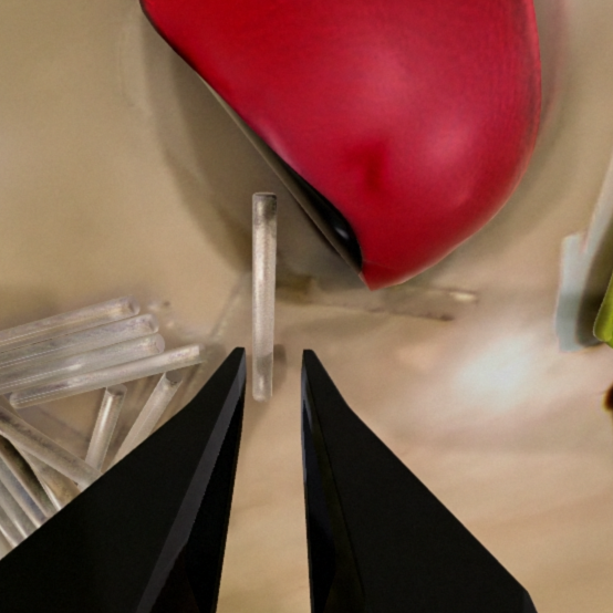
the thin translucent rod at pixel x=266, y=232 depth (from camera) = 0.10 metres
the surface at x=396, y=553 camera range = 0.04 metres
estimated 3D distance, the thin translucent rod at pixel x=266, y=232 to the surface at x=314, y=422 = 0.05 metres
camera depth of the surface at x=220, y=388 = 0.08 metres
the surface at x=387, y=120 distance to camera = 0.06 metres
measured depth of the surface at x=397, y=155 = 0.07 metres
